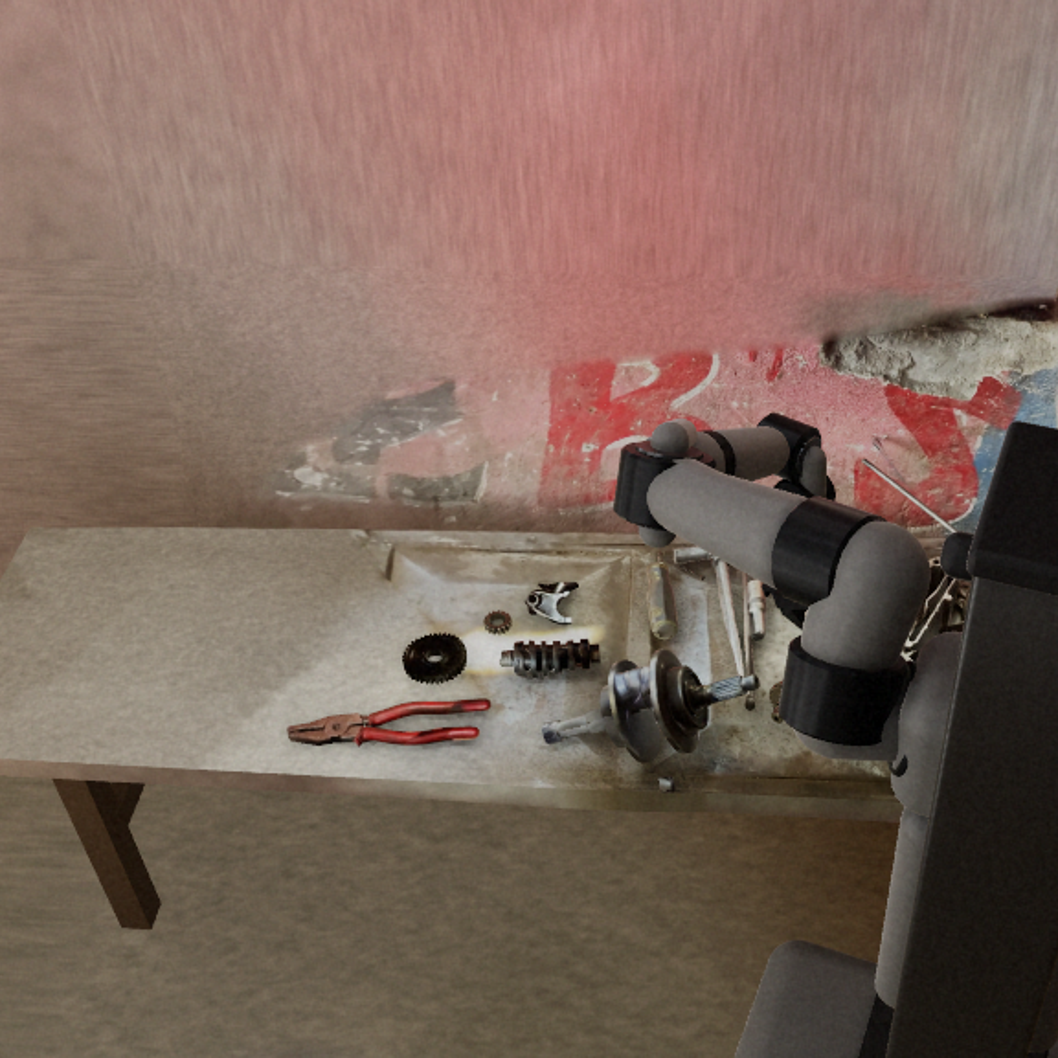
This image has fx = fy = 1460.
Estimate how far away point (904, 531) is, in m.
1.136
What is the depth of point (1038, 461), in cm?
85.0
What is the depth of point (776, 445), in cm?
152.4
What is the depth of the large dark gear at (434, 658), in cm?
173.4
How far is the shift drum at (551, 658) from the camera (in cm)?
169.6
